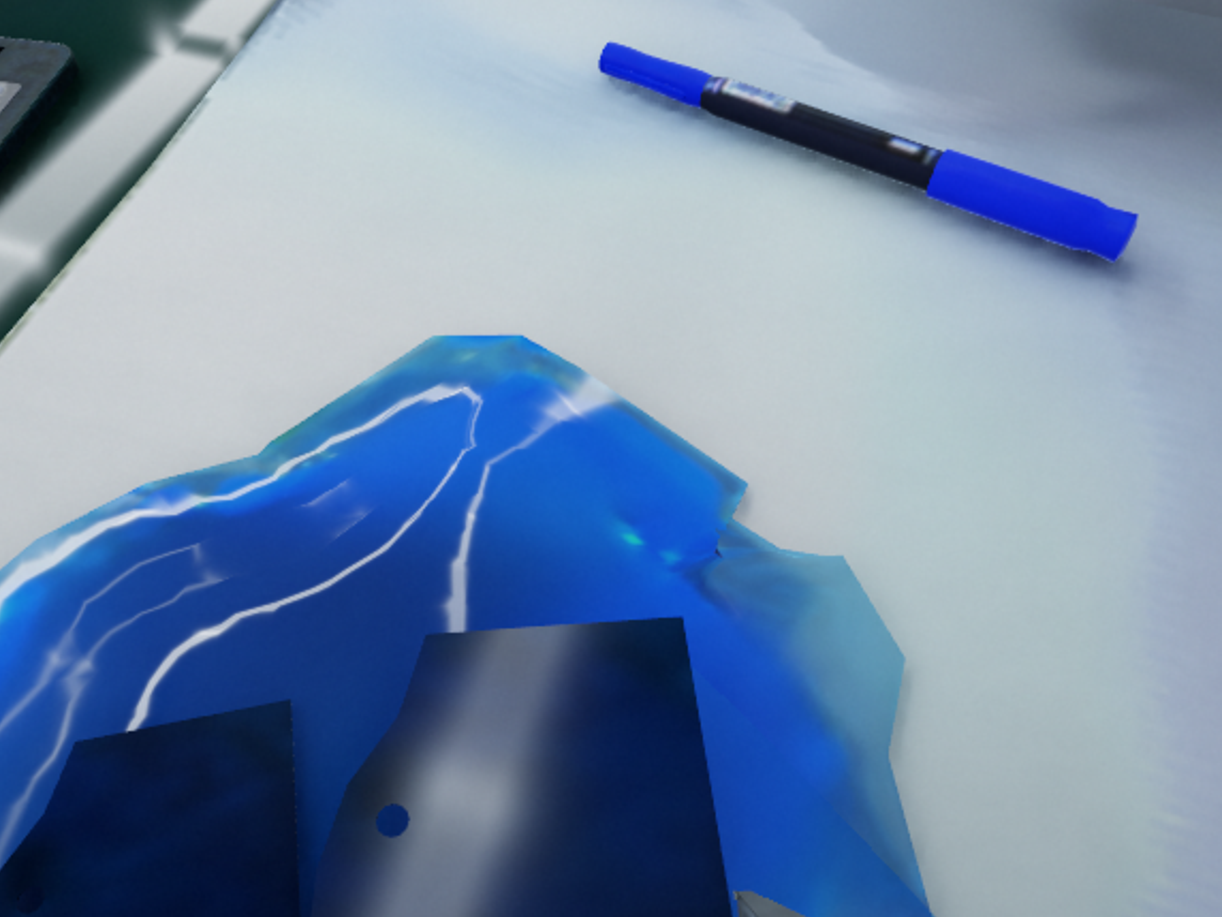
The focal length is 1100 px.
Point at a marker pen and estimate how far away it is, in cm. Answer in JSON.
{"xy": [678, 84], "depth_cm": 28.6}
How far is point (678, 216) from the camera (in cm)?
26.4
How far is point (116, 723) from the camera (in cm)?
16.9
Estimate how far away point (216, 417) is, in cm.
22.5
